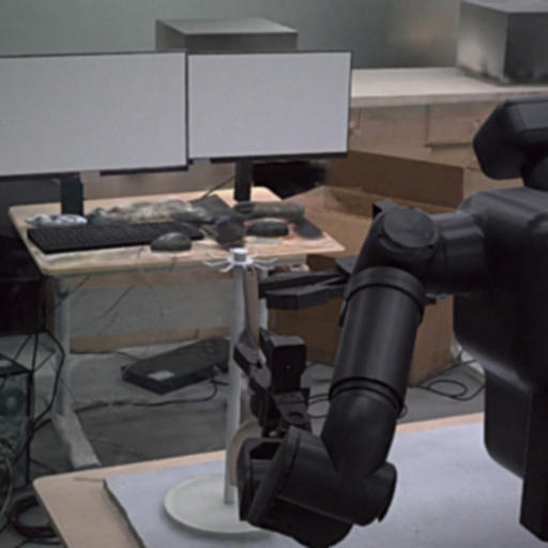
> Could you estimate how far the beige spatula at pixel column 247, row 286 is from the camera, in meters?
2.00
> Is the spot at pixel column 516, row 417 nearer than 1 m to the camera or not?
no
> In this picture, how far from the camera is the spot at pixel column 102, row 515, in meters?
2.20
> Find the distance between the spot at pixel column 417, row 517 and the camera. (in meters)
2.18
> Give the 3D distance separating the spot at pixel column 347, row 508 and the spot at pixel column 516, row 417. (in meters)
0.35
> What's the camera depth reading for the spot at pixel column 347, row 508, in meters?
1.45
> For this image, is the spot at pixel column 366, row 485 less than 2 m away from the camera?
yes
